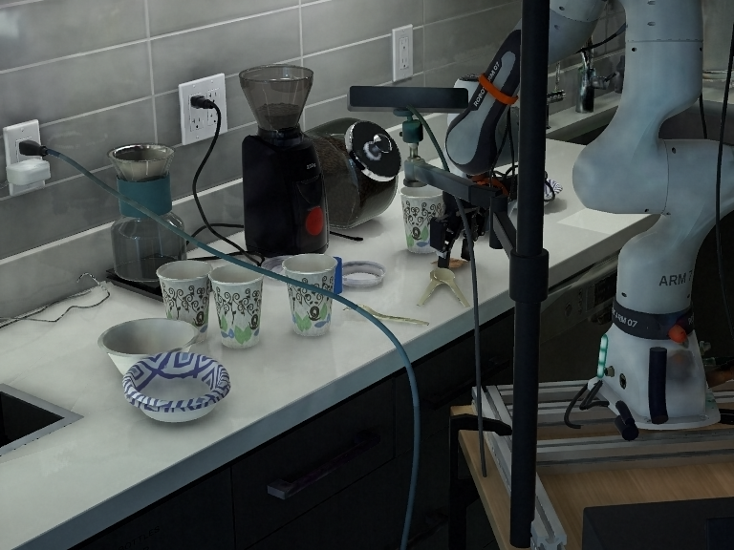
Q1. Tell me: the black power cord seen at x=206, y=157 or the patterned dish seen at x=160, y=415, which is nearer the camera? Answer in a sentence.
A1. Of the black power cord seen at x=206, y=157 and the patterned dish seen at x=160, y=415, the lower depth value goes to the patterned dish.

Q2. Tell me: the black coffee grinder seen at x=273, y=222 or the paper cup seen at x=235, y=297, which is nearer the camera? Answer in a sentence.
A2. Of the black coffee grinder seen at x=273, y=222 and the paper cup seen at x=235, y=297, the lower depth value goes to the paper cup.

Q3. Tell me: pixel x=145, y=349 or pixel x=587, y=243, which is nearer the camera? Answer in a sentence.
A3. Of pixel x=145, y=349 and pixel x=587, y=243, the lower depth value goes to pixel x=145, y=349.

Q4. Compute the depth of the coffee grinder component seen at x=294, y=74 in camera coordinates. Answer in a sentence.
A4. From where the picture was taken, the coffee grinder component seen at x=294, y=74 is about 251cm away.

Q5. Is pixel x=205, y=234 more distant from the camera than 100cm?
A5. Yep

